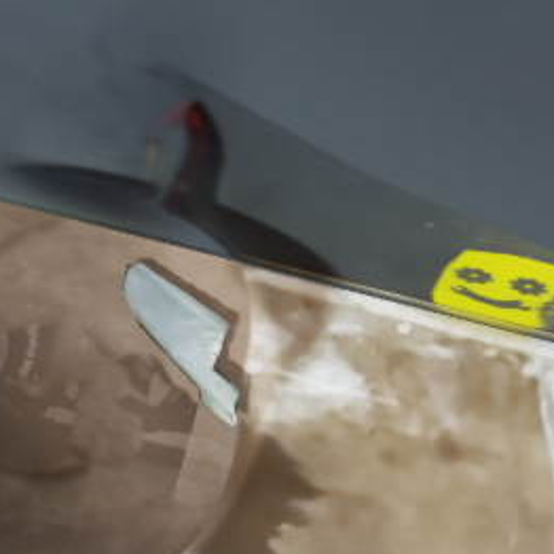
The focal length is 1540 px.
Find the real distance, not the image one, between the spot at pixel (x=127, y=269) and the spot at pixel (x=165, y=322). 3.7 centimeters
What's the depth to the spot at pixel (x=193, y=379)? 80.8 centimeters
Estimate how far from the lens the folded pale grey scrap at (x=151, y=299) is. 83.1 centimeters
what is distance of the spot at pixel (x=197, y=337) to the camera 81.9 centimeters
How far is the folded pale grey scrap at (x=151, y=299) away from the spot at pixel (x=220, y=322)? 4.0 centimeters
